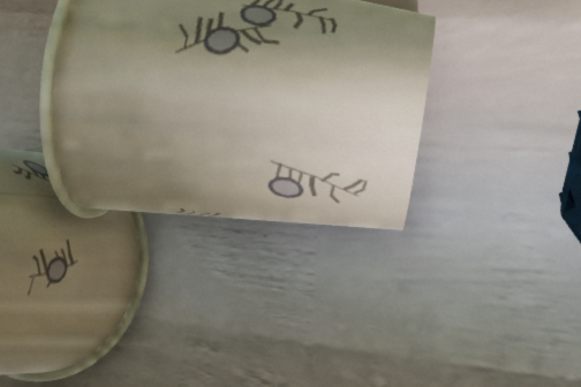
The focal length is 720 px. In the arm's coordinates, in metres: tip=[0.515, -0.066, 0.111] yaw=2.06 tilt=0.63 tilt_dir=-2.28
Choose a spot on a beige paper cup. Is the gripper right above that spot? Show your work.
Beige paper cup: at (128, 29)
Spot straight below the gripper: (349, 195)
Offset right in the image ≈ -0.047 m
Offset up in the image ≈ 0.034 m
Image right, in the arm's axes = (cos(yaw), sin(yaw)) = (cos(2.06), sin(2.06)) = (-0.470, 0.883)
Image up, in the arm's axes = (-sin(yaw), cos(yaw)) = (-0.883, -0.470)
Move = offset right × image right + offset up × image up = -0.047 × (-0.470, 0.883) + 0.034 × (-0.883, -0.470) = (-0.008, -0.057) m
New position = tip + move = (0.515, -0.066) + (-0.008, -0.057) = (0.507, -0.123) m
Distance to move = √((-0.008)² + (-0.057)²) = 0.058 m
Lined up (within 0.02 m)? 0.058 ≥ 0.02, so no
